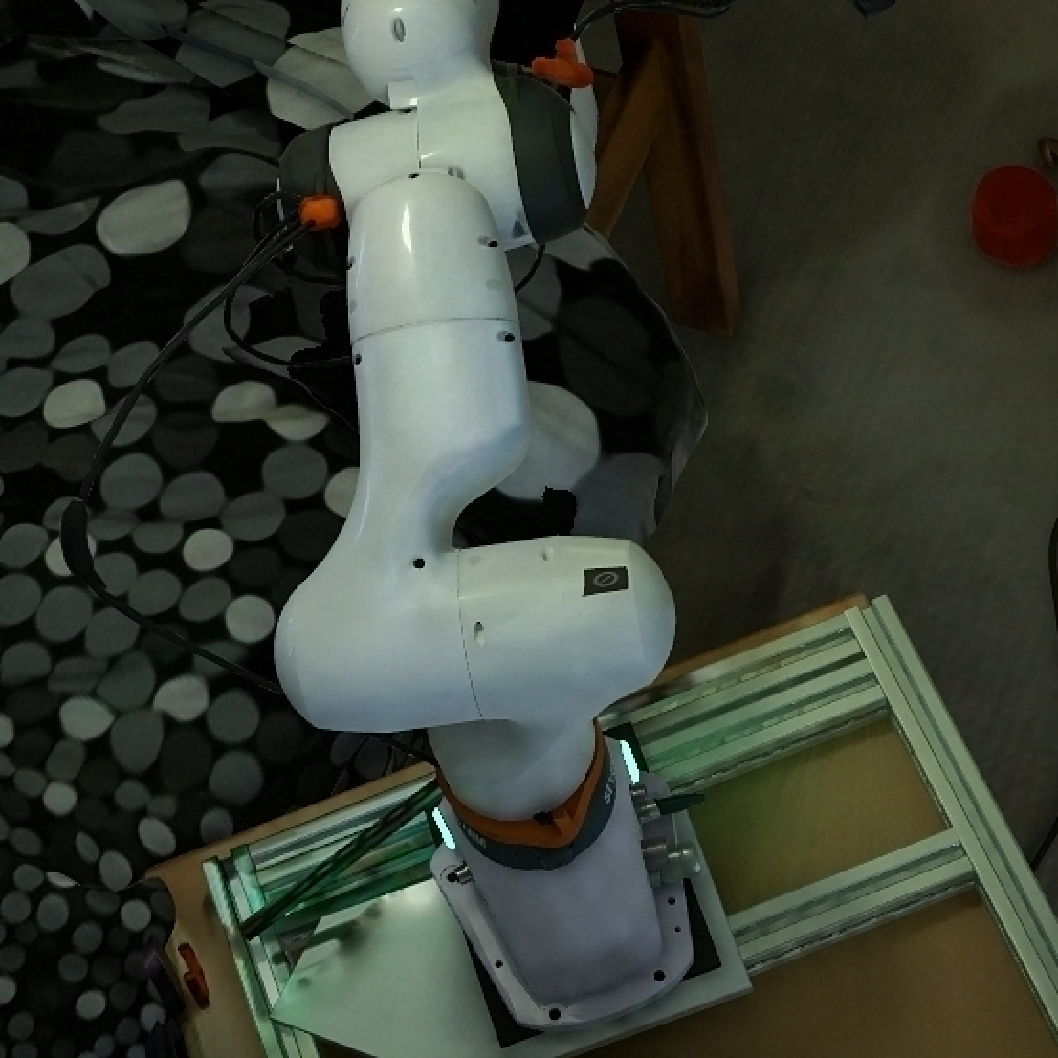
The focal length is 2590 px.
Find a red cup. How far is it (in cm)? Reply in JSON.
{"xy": [1016, 211], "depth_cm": 302.7}
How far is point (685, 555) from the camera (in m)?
2.948
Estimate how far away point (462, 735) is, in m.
1.730
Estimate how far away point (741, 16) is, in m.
3.326
